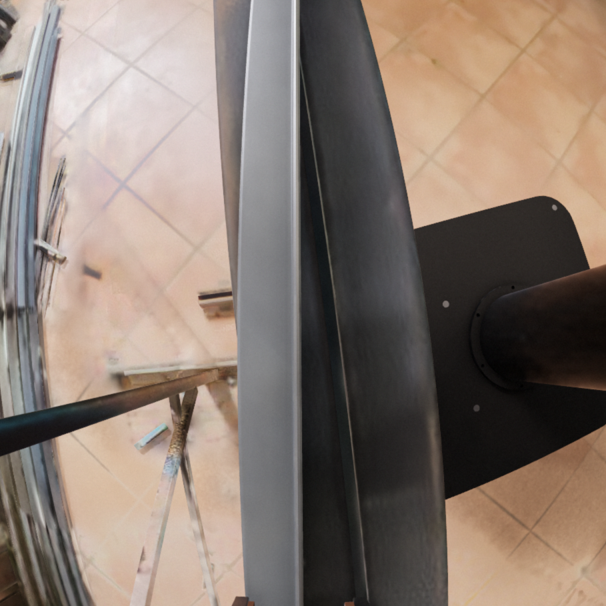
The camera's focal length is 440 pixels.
Which one's nearer, point (343, 33) or point (40, 519)? Reply in plain English.
The nearer one is point (343, 33).
Which one's nearer, the steel bars seen at (21, 404) or point (393, 315)? Reply in plain English.
The nearer one is point (393, 315).
Which one's nearer, point (259, 344) or point (23, 139)? Reply in plain English.
The nearer one is point (259, 344).
Which one's nearer, point (360, 112) or point (483, 245)? Reply in plain English.
The nearer one is point (360, 112).
Find the real distance, not the image one, between point (40, 519) and point (259, 344). Reply in plain English.
The distance is about 131.6 cm.
What distance separates the steel bars seen at (21, 404) from point (360, 112)? Reply in plain English.
That's roughly 128.3 cm.
Find the real distance, not the image one, between point (483, 245) and point (393, 315). Reply in plain English.
Close to 68.5 cm.
